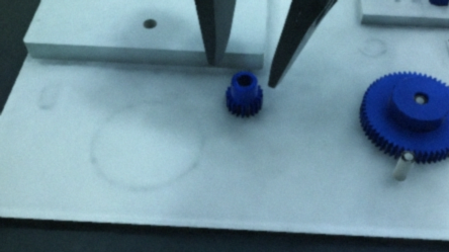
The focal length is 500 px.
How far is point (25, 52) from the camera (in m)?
0.333
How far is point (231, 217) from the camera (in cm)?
25.9
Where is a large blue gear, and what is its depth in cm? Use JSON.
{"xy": [406, 121], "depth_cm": 27.8}
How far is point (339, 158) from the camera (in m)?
0.282
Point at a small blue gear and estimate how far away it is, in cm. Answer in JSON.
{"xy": [244, 100], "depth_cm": 29.0}
